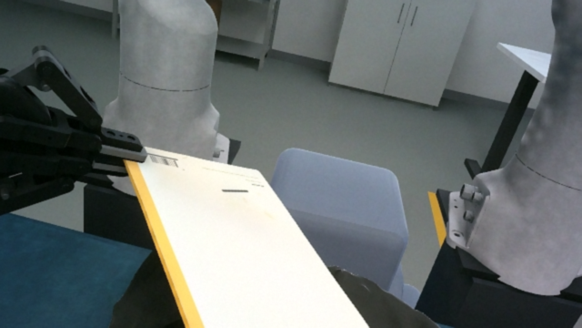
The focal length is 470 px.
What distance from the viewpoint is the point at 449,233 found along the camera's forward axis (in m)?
0.644

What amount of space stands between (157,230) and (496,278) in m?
0.454

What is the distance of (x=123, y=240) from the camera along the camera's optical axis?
2.037 ft

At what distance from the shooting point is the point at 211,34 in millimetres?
544

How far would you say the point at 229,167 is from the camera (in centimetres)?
44.5

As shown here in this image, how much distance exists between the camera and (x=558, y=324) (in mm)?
595

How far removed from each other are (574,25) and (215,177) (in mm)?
357

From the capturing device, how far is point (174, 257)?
0.966 ft

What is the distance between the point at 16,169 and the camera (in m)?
0.315

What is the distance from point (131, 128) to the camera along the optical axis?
1.856 ft

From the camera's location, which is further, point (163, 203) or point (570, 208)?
point (570, 208)

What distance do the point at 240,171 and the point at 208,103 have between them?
188 millimetres

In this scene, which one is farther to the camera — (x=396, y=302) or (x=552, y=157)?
(x=552, y=157)

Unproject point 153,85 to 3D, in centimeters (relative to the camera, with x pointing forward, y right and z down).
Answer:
(53.6, -15.7, -9.0)

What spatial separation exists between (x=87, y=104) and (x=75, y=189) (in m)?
1.740

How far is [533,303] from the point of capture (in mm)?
586

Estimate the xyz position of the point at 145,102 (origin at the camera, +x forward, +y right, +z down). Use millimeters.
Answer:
(547, -169, -71)

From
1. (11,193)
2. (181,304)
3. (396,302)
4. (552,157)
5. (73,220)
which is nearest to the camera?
(181,304)

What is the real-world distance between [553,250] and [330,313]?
36.8cm

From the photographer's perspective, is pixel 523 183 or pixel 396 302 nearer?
pixel 396 302

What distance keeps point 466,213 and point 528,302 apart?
0.132m

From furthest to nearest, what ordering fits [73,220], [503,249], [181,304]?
[73,220]
[503,249]
[181,304]

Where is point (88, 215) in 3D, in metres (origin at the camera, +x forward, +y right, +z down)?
(0.610, -0.262, 0.066)
